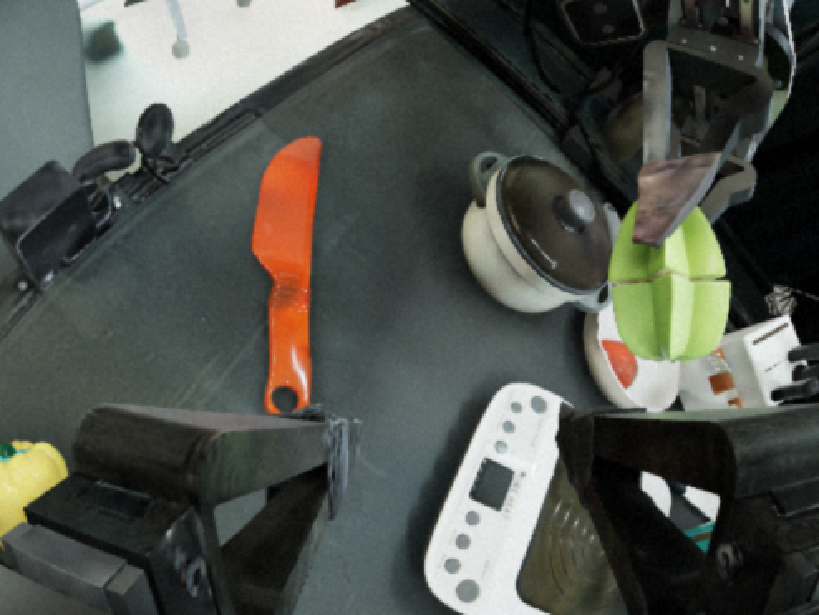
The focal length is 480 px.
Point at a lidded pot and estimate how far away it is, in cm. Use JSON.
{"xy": [546, 191], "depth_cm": 33.4}
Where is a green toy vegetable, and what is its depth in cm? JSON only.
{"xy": [663, 309], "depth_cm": 16.9}
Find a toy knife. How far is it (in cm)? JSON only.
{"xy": [295, 196], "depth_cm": 29.3}
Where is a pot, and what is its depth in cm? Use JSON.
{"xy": [488, 227], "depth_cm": 32.6}
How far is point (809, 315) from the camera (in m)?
0.67
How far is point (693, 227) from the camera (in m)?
0.18
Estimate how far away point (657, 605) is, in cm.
6.4
